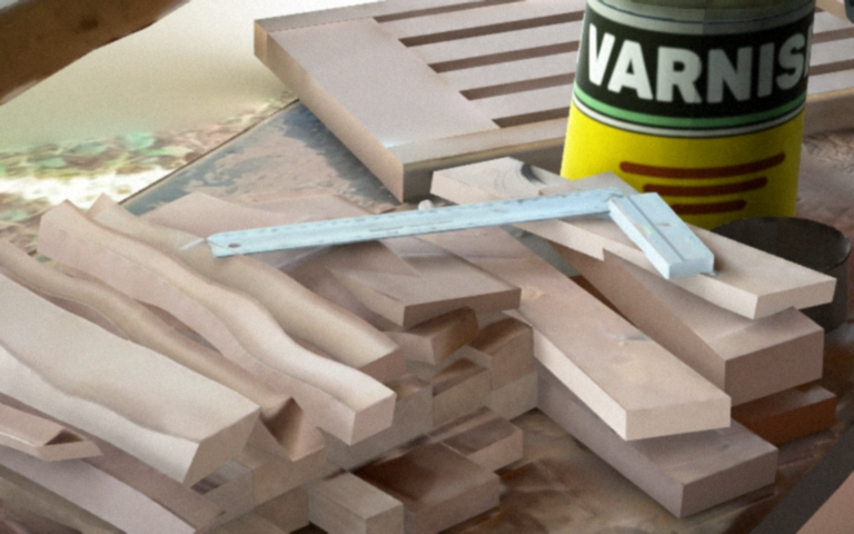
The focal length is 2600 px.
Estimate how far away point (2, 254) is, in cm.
161.7
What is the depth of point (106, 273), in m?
1.63
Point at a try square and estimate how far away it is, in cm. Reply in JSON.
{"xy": [676, 249], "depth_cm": 160.0}
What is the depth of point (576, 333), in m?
1.58
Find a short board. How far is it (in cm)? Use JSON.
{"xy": [440, 280], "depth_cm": 160.9}
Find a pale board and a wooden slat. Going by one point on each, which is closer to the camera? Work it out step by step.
Pale board: pixel (737, 284), depth ~ 157.2 cm
Wooden slat: pixel (30, 429), depth ~ 140.9 cm
Comparison: 140.9 < 157.2
Closer: wooden slat
